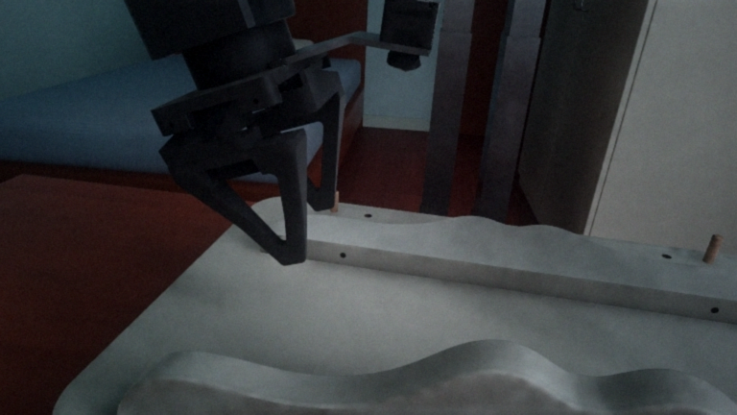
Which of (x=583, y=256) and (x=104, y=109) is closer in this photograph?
(x=583, y=256)

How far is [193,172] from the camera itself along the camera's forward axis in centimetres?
22.2

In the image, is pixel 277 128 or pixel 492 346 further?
pixel 277 128

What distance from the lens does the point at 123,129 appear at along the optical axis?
1616 millimetres

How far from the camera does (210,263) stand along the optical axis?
1.173 ft

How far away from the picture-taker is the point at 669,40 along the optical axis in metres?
1.301

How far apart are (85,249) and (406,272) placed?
1.199ft

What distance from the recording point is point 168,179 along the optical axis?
166.9 centimetres

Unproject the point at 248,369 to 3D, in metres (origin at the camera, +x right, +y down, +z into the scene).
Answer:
(-0.052, 0.070, 0.204)

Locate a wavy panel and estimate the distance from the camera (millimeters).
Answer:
(443, 254), 350 millimeters

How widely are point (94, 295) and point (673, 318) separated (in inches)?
18.75

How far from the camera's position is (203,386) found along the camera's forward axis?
19.6 cm

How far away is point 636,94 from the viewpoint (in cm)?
137.0

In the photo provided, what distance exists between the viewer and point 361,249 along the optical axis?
35.3 centimetres

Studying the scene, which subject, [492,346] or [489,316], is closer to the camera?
[492,346]

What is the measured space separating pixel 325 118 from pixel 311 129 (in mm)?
1506

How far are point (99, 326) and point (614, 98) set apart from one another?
4.869ft

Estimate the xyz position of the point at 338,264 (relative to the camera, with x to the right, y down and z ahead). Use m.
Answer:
(-0.023, 0.044, 0.364)
